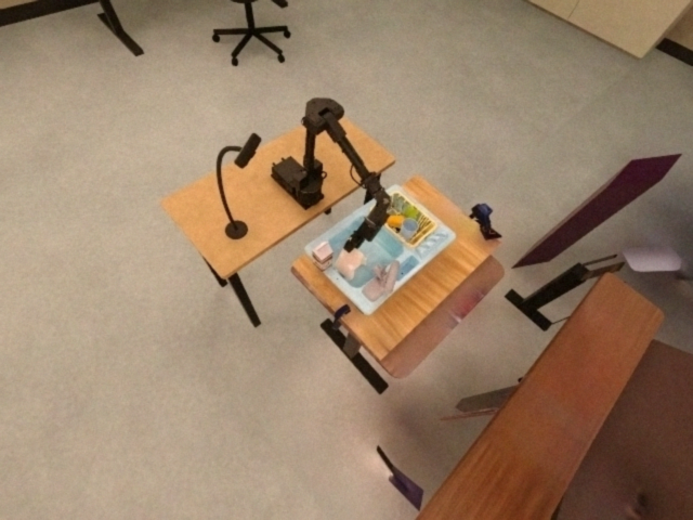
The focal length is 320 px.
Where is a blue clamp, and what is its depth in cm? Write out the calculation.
Location: (482, 210)
Opposite edges: (475, 205), (498, 238)
Span in pixels = sqrt((498 - 475)**2 + (238 - 205)**2) = 40 px
True span ~ 13.8 cm
Distance from the camera = focal length * true span / span in pixels = 320 * 13.8 / 40 = 110.4 cm
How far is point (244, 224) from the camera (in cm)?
107.0
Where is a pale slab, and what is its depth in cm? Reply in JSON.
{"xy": [350, 261], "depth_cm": 91.1}
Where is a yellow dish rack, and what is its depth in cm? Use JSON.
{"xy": [418, 238], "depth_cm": 100.6}
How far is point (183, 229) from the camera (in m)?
1.055
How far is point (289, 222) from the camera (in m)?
1.101
